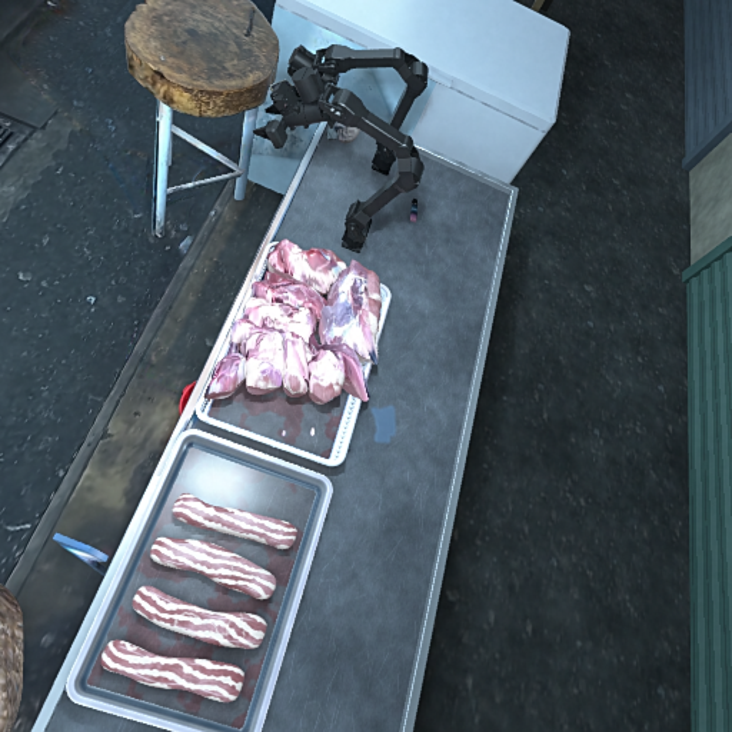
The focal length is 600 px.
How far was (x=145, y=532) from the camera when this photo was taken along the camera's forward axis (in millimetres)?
1363

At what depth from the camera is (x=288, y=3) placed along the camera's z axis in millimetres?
2095

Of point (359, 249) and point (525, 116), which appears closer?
point (359, 249)

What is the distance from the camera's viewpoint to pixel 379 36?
212.0cm

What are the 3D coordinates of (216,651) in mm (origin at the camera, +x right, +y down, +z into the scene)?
(-327, 624, 1316)

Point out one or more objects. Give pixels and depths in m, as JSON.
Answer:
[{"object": "metal chopping block stand", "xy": [157, 230], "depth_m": 2.597}, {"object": "round wooden chopping block", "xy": [219, 37], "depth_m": 2.054}]

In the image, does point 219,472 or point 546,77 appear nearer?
point 219,472

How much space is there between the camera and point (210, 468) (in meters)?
1.483

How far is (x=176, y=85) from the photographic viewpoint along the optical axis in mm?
1918

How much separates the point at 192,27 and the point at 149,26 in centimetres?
13.8

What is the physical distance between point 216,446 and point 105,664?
51.1 cm

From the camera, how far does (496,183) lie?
7.279ft

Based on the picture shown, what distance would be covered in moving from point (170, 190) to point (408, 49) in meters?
1.075

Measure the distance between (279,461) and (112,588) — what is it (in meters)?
0.455

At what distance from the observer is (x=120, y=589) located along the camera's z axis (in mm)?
1305

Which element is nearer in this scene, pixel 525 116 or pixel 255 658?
pixel 255 658

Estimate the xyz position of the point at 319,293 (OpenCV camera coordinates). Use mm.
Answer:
(-136, -211, 1758)

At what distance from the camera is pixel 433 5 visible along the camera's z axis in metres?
2.301
